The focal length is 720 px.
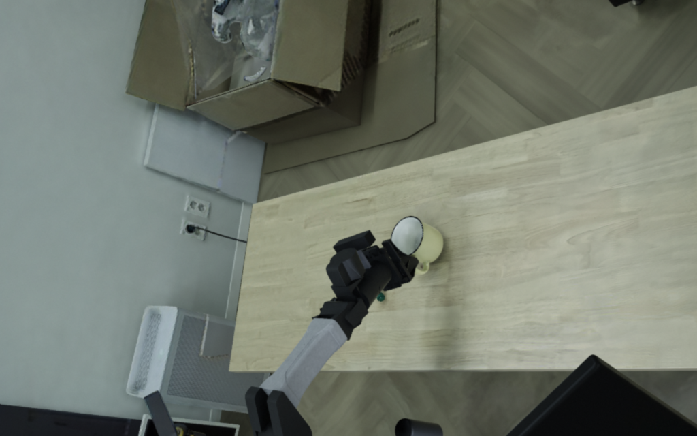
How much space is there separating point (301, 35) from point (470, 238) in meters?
1.50

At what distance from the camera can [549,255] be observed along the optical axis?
1.44 metres

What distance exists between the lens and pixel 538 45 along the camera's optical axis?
2.50m

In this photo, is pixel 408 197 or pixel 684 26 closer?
pixel 408 197

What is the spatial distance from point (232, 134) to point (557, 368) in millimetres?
2334

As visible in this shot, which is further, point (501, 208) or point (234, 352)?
point (234, 352)

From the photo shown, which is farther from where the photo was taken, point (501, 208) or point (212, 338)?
point (212, 338)

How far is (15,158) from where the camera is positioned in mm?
2697

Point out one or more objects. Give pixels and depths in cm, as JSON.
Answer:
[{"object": "flattened carton", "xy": [410, 60], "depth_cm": 292.8}]

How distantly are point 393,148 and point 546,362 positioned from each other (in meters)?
1.60

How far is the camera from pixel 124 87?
3.06 meters

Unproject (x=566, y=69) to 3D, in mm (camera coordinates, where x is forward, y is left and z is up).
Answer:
(2387, -724, 493)

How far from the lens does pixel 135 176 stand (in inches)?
119.73

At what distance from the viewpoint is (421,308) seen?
163.4cm

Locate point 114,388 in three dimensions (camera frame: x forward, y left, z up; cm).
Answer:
(285.0, 92.6, -67.5)

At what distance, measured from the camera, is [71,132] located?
2.87 meters

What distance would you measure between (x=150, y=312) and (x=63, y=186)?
1.964 ft

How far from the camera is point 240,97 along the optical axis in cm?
290.4
